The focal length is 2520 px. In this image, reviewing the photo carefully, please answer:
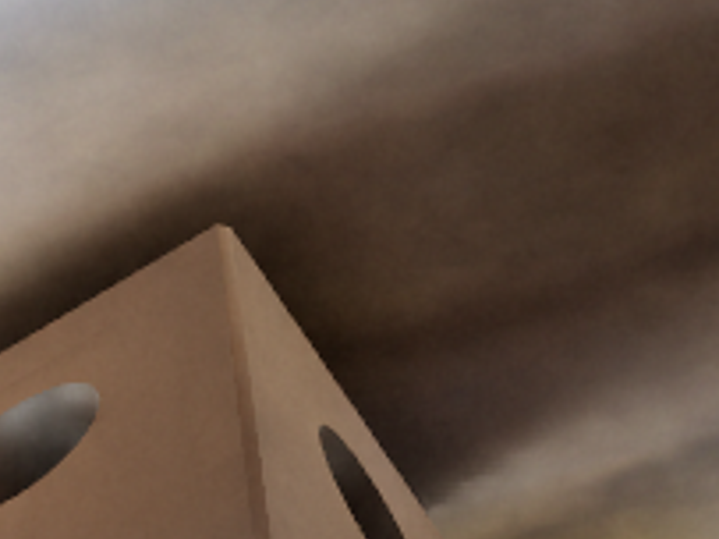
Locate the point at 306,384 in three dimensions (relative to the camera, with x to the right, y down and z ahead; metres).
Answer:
(-0.003, 0.007, 0.150)

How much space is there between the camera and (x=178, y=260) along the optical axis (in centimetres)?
15.3

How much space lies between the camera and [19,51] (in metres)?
0.16

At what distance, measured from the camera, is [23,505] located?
0.14 metres

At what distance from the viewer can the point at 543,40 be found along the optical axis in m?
0.16

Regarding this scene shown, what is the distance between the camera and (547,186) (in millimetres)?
166

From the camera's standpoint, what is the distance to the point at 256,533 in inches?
4.72

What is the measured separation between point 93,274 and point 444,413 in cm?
2.6

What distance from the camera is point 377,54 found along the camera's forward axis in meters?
0.16

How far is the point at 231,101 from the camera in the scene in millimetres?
162

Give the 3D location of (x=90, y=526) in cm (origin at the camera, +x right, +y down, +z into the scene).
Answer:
(-1.4, 1.3, 13.0)

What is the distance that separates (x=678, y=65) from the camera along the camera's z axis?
0.16 m

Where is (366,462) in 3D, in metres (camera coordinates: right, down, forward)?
(0.000, 0.012, 0.154)
